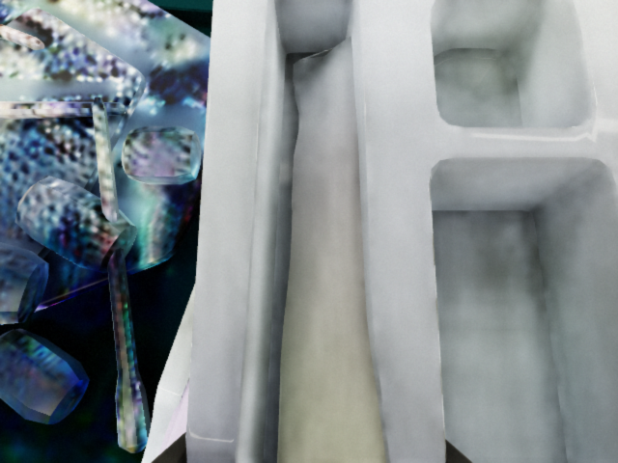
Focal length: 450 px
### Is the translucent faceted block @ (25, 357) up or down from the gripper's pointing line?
down

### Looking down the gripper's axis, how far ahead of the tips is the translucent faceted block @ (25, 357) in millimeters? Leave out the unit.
98

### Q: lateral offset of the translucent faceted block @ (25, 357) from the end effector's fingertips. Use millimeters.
left 133

